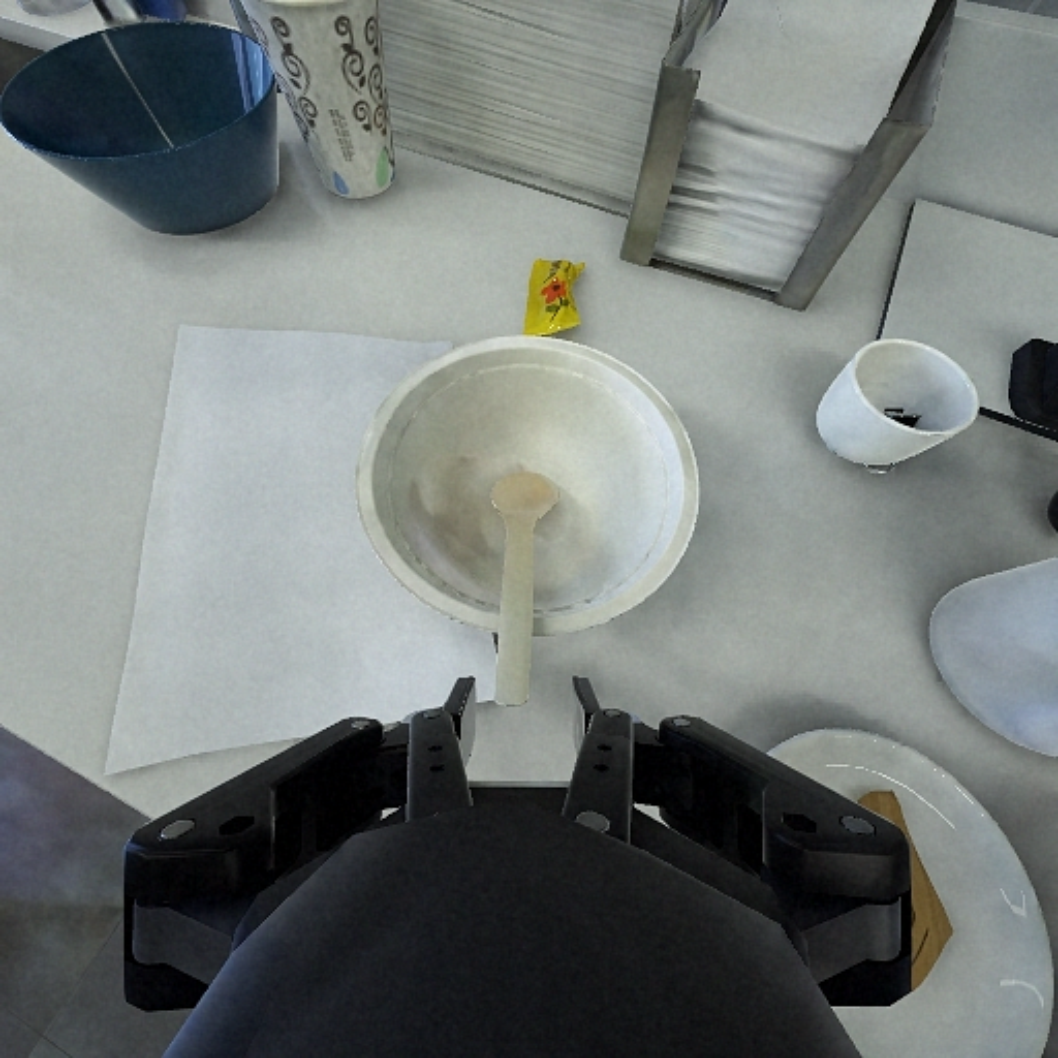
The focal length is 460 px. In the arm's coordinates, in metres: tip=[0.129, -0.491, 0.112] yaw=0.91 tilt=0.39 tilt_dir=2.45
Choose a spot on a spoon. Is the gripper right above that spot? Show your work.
Spoon: at (515, 501)
Spot straight below the gripper: (523, 709)
Error right in the image ≈ -0.005 m
Error up in the image ≈ 0.106 m
Image right, in the arm's axes = (cos(yaw), sin(yaw)) = (cos(0.91), sin(0.91)) = (0.614, 0.790)
Image up, in the arm's axes = (-sin(yaw), cos(yaw)) = (-0.790, 0.614)
Move = error right · image right + error up · image up = -0.005 · (0.614, 0.790) + 0.106 · (-0.790, 0.614) = (-0.087, 0.061) m
Target = tip + move = (0.129, -0.491) + (-0.087, 0.061) = (0.042, -0.430) m
Length of the move = √((-0.087)² + 0.061²) = 0.106 m
Lined up (within 0.02 m)? 0.106 ≥ 0.02, so no
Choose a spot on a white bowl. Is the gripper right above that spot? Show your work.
White bowl: at (426, 534)
Spot straight below the gripper: (523, 709)
Error right in the image ≈ -0.048 m
Error up in the image ≈ 0.080 m
Image right, in the arm's axes = (cos(yaw), sin(yaw)) = (cos(0.91), sin(0.91)) = (0.614, 0.790)
Image up, in the arm's axes = (-sin(yaw), cos(yaw)) = (-0.790, 0.614)
Move = error right · image right + error up · image up = -0.048 · (0.614, 0.790) + 0.080 · (-0.790, 0.614) = (-0.093, 0.011) m
Target = tip + move = (0.129, -0.491) + (-0.093, 0.011) = (0.036, -0.480) m
Length of the move = √((-0.093)² + 0.011²) = 0.094 m
Lined up (within 0.02 m)? 0.094 ≥ 0.02, so no
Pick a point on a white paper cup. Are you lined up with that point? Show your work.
White paper cup: at (333, 60)
Spot straight below the gripper: (523, 709)
Error right in the image ≈ -0.121 m
Error up in the image ≈ 0.375 m
Image right, in the arm's axes = (cos(yaw), sin(yaw)) = (cos(0.91), sin(0.91)) = (0.614, 0.790)
Image up, in the arm's axes = (-sin(yaw), cos(yaw)) = (-0.790, 0.614)
Move = error right · image right + error up · image up = -0.121 · (0.614, 0.790) + 0.375 · (-0.790, 0.614) = (-0.371, 0.135) m
Target = tip + move = (0.129, -0.491) + (-0.371, 0.135) = (-0.242, -0.356) m
Length of the move = √((-0.371)² + 0.135²) = 0.395 m
Lined up (within 0.02 m)? 0.395 ≥ 0.02, so no
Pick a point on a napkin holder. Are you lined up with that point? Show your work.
Napkin holder: at (674, 108)
Spot straight below the gripper: (523, 709)
Error right in the image ≈ 0.083 m
Error up in the image ≈ 0.310 m
Image right, in the arm's axes = (cos(yaw), sin(yaw)) = (cos(0.91), sin(0.91)) = (0.614, 0.790)
Image up, in the arm's axes = (-sin(yaw), cos(yaw)) = (-0.790, 0.614)
Move = error right · image right + error up · image up = 0.083 · (0.614, 0.790) + 0.310 · (-0.790, 0.614) = (-0.194, 0.256) m
Target = tip + move = (0.129, -0.491) + (-0.194, 0.256) = (-0.065, -0.235) m
Length of the move = √((-0.194)² + 0.256²) = 0.321 m
Lined up (within 0.02 m)? 0.321 ≥ 0.02, so no
